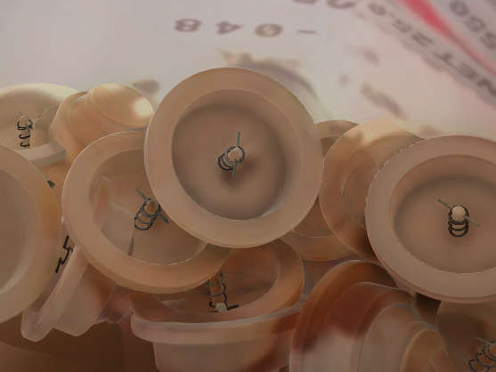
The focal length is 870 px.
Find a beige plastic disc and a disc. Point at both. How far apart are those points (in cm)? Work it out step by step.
Beige plastic disc: at (445, 190), depth: about 40.7 cm
Disc: at (234, 180), depth: about 39.3 cm
Offset across the image: about 9.9 cm
Depth offset = 40.7 - 39.3 = 1.4 cm
Total distance = sqrt(offset across the image^2 + depth offset^2) = sqrt(9.9^2 + 1.4^2) = 10.0 cm
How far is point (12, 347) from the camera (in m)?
0.456
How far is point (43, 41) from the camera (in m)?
0.519
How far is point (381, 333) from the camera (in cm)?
35.0
